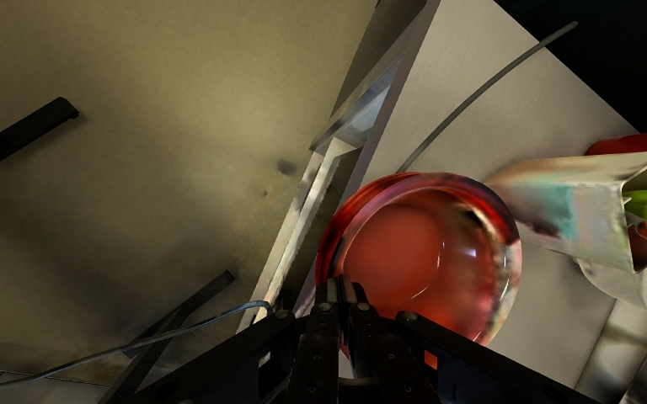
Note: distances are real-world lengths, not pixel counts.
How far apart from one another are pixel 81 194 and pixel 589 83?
5.449 feet

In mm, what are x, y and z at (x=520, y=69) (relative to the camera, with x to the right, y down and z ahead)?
(228, -154, 228)

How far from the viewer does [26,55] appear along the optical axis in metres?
0.81

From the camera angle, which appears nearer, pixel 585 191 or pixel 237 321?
pixel 585 191

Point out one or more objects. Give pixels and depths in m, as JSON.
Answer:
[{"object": "red utensil", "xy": [630, 219], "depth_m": 0.144}]

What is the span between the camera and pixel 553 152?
25.4cm

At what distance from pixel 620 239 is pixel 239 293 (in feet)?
4.23

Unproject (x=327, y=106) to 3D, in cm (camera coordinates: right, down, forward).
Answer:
(2.1, -52.9, 109.0)

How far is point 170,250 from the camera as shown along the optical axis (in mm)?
1014

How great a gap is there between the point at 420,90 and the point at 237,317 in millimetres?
1347

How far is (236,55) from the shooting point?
970 millimetres

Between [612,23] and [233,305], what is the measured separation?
1468mm

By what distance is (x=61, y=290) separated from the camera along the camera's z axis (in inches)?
36.91

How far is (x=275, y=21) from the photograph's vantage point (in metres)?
0.99

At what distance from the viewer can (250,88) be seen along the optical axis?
100.1 centimetres

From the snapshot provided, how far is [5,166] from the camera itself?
2.763ft

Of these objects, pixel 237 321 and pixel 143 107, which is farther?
pixel 237 321

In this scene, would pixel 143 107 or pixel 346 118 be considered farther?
pixel 143 107
